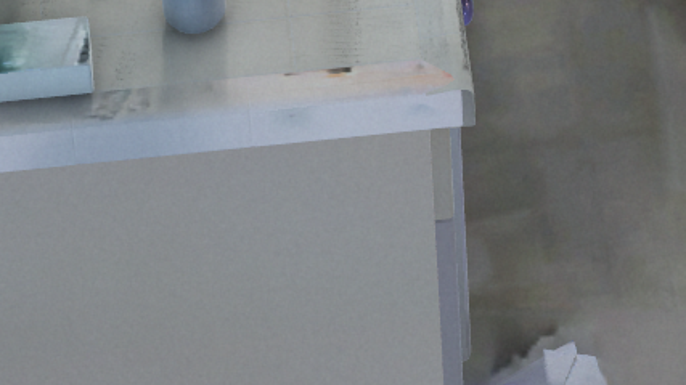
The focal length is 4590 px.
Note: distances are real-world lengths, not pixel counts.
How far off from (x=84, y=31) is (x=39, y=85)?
0.063 meters

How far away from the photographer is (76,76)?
405.7cm

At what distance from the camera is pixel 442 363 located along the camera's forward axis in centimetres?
439.1

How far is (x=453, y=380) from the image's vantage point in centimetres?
441.2

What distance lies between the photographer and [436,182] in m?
4.180

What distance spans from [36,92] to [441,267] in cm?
44.7

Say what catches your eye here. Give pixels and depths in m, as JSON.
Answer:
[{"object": "grey panel", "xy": [449, 350], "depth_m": 4.375}, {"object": "drawer", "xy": [441, 193], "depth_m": 4.193}, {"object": "box", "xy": [10, 60], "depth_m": 4.056}]

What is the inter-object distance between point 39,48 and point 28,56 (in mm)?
13

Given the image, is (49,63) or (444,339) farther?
(444,339)

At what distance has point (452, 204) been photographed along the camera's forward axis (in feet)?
13.810

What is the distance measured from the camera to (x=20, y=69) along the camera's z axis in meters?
4.048

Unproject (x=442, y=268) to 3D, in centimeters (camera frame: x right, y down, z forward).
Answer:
(9.3, 7.1, 427.8)

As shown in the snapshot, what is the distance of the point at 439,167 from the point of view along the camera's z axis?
4.165 meters

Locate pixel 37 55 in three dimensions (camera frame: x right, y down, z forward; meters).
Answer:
(-0.270, -0.121, 4.058)

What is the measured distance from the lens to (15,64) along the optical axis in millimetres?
4052

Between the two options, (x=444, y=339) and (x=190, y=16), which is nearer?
(x=190, y=16)
